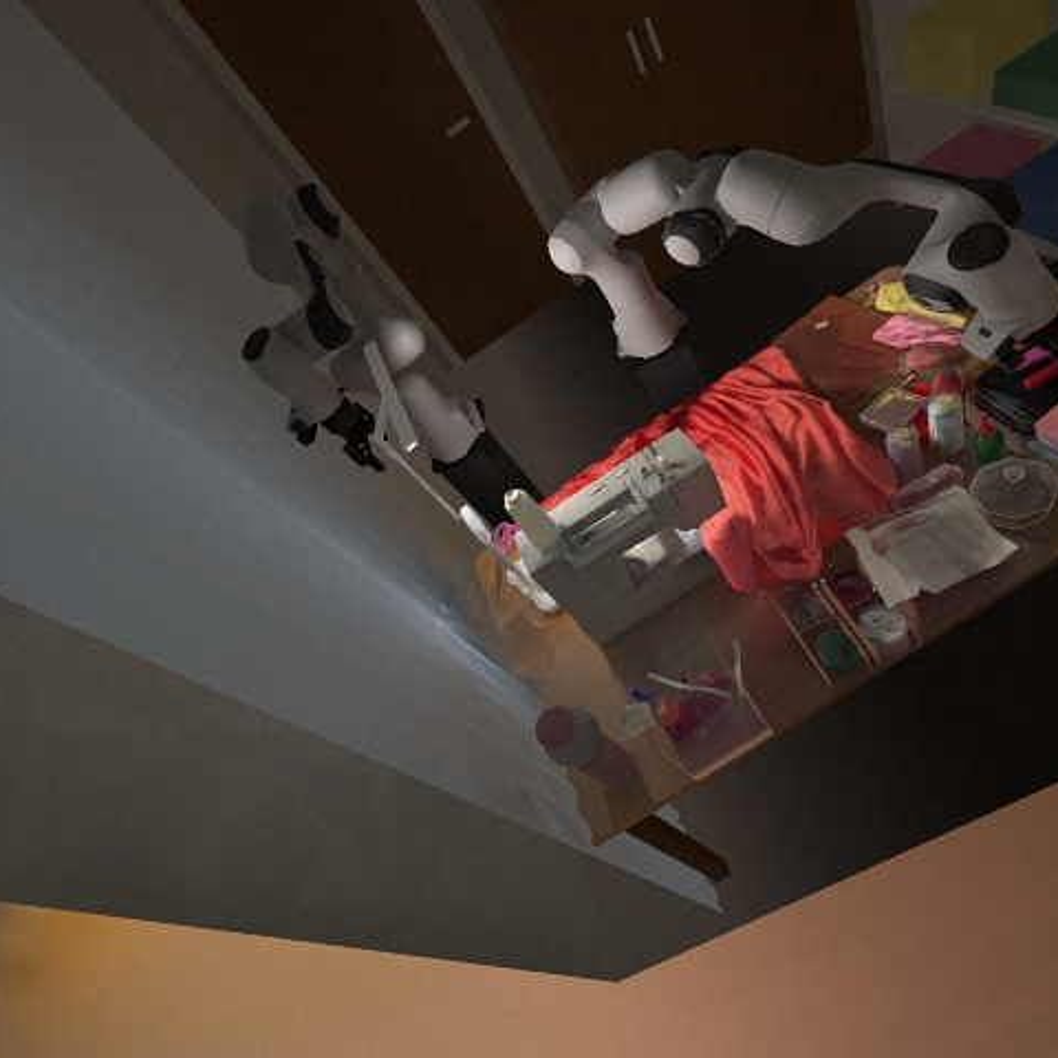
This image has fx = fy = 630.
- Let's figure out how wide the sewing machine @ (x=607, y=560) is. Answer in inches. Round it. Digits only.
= 14
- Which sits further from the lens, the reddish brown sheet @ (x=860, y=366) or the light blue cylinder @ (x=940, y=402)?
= reddish brown sheet
